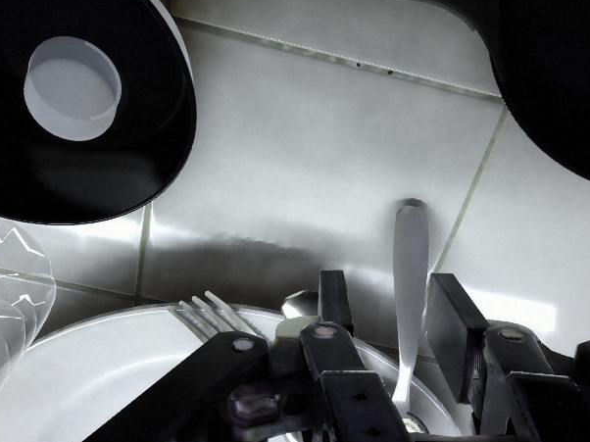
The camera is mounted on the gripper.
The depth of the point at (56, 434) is 252 millimeters.
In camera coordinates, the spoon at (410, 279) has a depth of 195 millimeters.
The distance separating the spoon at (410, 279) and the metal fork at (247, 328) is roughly 61 millimeters.
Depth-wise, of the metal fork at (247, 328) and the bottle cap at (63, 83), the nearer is the bottle cap.
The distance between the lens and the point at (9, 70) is 180 millimeters.
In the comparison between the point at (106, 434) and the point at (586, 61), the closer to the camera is the point at (106, 434).
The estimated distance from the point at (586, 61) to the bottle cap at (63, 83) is 156 millimeters.
